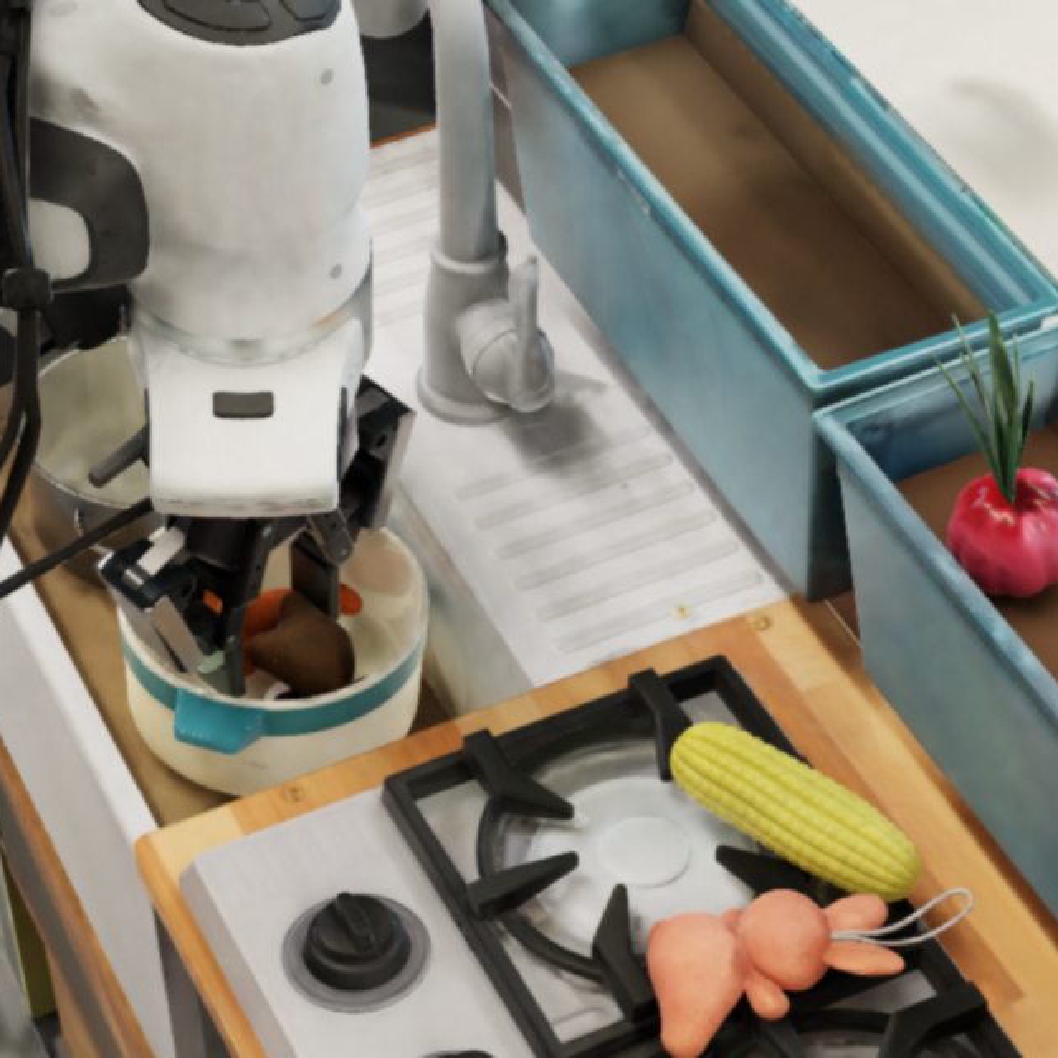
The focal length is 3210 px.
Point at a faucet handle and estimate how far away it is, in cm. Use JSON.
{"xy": [505, 338], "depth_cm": 124.2}
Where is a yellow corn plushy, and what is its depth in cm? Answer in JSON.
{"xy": [834, 853], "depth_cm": 106.5}
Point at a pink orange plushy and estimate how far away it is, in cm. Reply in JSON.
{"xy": [728, 957], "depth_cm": 103.3}
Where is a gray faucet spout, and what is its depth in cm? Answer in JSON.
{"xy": [476, 194], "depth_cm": 123.0}
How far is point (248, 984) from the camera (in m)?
1.090
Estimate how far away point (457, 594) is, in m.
1.266
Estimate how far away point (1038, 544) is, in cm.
100.5
